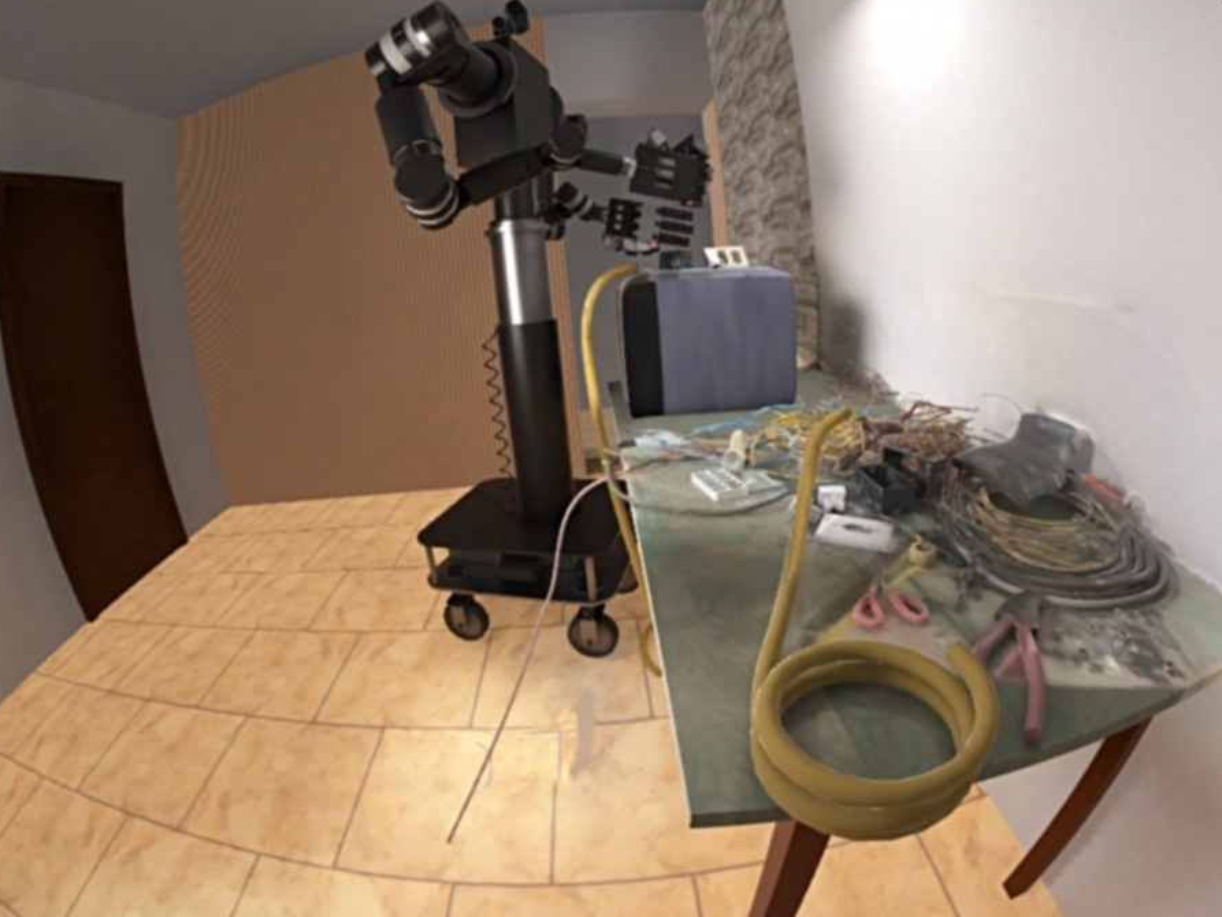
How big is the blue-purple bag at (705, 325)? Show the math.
Actual span: about 36.0 cm
Opposite edges: (702, 269), (712, 413)
Span in pixels = sqrt((712 - 702)^2 + (413 - 269)^2) = 144 px
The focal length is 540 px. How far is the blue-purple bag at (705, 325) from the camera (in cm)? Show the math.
Distance = focal length * actual span / span in pixels = 540 * 36.0 / 144 = 135.0 cm
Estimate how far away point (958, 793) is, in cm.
25.8
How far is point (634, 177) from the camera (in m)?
1.05
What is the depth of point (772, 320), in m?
1.27
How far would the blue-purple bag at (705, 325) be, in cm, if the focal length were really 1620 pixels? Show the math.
Distance = focal length * actual span / span in pixels = 1620 * 36.0 / 144 = 405.0 cm
